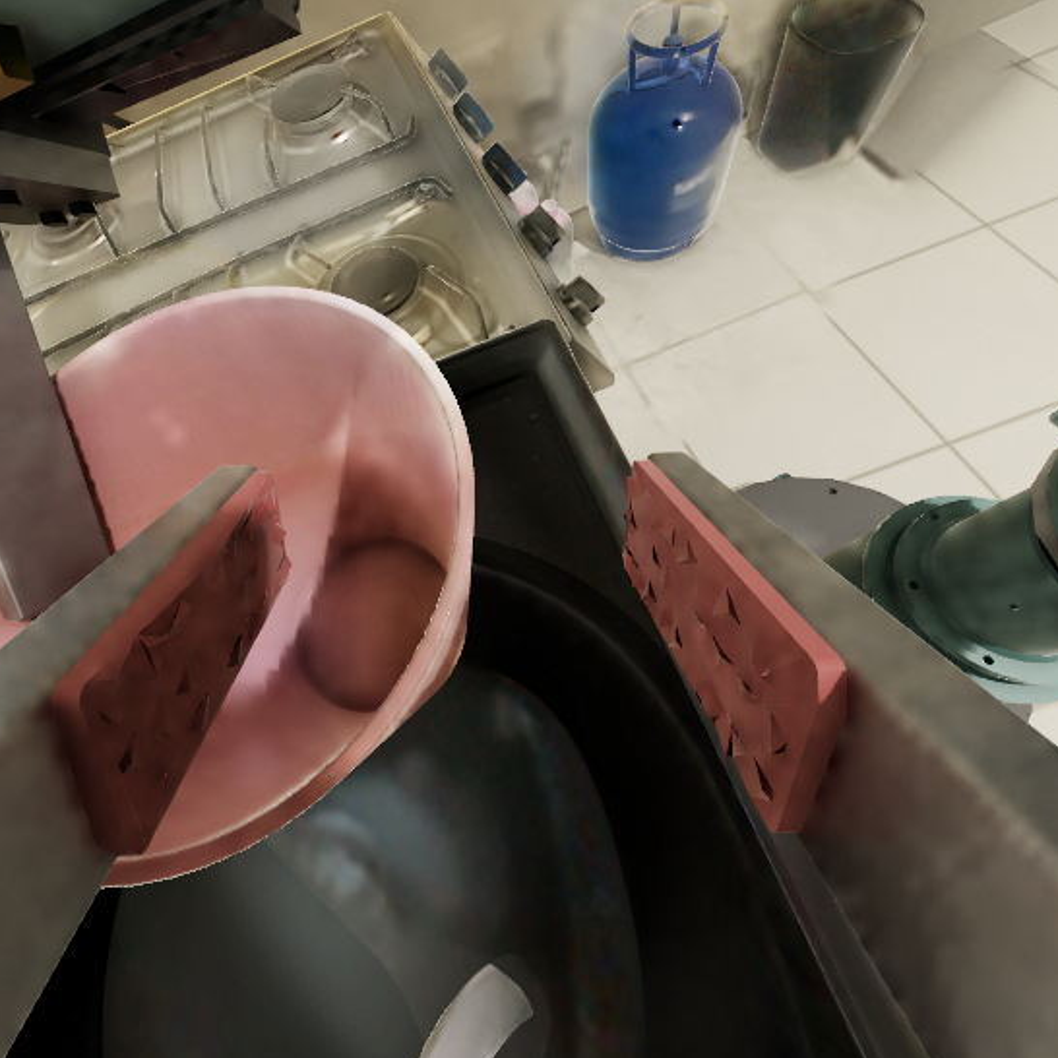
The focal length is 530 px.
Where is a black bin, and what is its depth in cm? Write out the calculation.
Pixel: (797, 134)
Endpoints: (781, 48), (881, 103)
Apparent size = √((881 - 781)² + (103 - 48)²) = 114 px
Real size ≈ 28.4 cm
Distance = focal length × real size / apparent size = 530 × 28.4 / 114 = 132.0 cm
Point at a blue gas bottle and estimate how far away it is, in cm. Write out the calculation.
Pixel: (667, 196)
Endpoints: (593, 108), (736, 146)
Apparent size = √((736 - 593)² + (146 - 108)²) = 148 px
Real size ≈ 32.9 cm
Distance = focal length × real size / apparent size = 530 × 32.9 / 148 = 117.8 cm
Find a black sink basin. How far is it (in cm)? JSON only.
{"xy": [650, 770], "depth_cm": 27.9}
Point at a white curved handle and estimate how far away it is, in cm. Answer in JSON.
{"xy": [446, 1049], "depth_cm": 30.6}
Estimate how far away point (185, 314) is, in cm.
10.7
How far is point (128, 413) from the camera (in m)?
0.115
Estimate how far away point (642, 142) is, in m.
1.138
